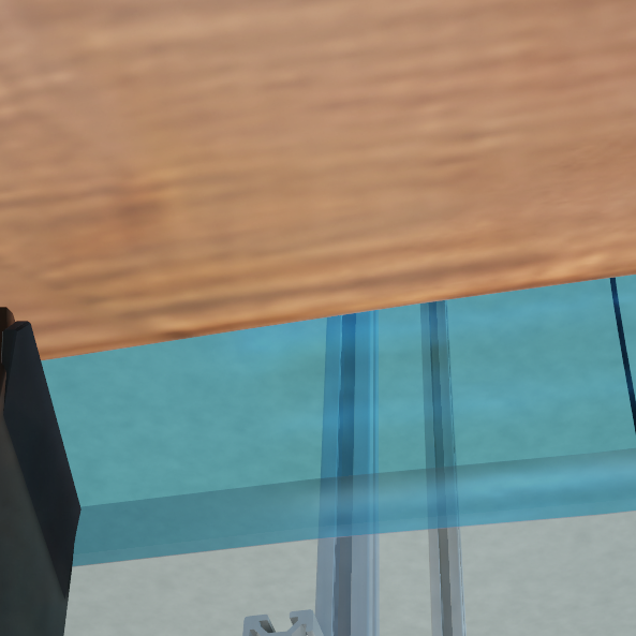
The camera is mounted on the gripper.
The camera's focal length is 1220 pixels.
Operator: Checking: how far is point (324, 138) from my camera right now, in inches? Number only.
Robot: 6.9
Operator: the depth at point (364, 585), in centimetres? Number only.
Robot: 43.7
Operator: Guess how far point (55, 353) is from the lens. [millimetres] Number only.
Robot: 209
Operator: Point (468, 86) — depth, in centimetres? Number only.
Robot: 16.8
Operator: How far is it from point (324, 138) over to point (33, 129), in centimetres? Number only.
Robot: 4.1
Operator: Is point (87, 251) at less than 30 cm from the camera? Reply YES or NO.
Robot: YES
